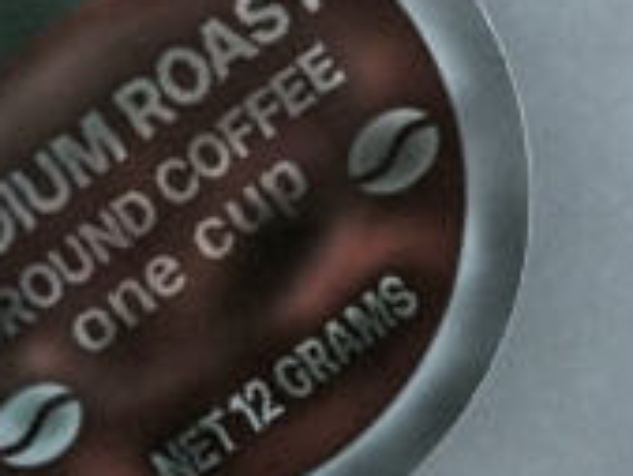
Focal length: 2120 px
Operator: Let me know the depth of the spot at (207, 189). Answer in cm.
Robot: 13.7 centimetres
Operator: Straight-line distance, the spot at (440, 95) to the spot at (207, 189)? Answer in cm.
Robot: 1.6 centimetres
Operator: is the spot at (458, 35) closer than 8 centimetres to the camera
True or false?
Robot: false
